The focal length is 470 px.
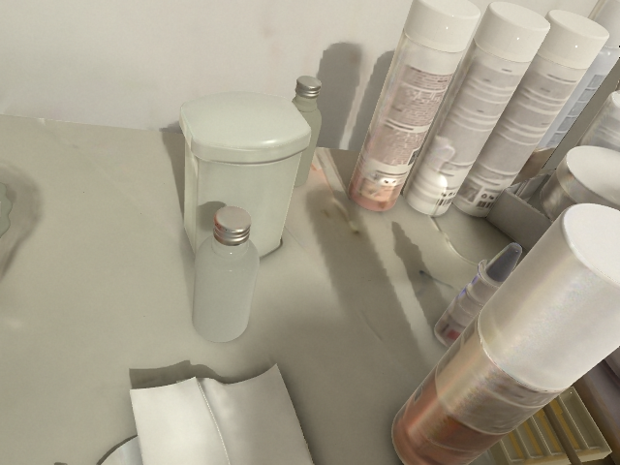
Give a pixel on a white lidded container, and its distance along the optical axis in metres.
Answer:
(282, 133), 0.299 metres

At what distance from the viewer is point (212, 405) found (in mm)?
268

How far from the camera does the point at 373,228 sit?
0.423 m

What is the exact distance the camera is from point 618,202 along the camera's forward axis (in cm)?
37.2

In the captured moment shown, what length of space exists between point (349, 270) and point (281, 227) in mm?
67

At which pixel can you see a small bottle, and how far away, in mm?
(221, 275), 263 mm

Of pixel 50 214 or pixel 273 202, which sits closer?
pixel 273 202

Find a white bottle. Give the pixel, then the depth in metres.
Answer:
[484,82], 0.355 metres

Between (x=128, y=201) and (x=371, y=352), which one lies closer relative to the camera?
(x=371, y=352)

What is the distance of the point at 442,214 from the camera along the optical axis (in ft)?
1.498

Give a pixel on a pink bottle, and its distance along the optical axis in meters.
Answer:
(454, 434), 0.236 meters

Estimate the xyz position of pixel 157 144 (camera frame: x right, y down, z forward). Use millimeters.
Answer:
(-144, -83, 441)

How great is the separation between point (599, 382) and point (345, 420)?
179mm

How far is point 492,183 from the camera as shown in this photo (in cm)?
43.3

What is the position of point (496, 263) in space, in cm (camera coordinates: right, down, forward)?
(11.7, 2.0, 29.2)

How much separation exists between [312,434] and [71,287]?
188 mm

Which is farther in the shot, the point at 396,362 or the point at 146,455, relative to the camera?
the point at 396,362

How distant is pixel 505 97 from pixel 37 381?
37.6 centimetres

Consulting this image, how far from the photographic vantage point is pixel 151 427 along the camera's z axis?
248 millimetres

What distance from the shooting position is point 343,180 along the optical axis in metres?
0.462

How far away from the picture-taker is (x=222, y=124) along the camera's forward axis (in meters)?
0.292
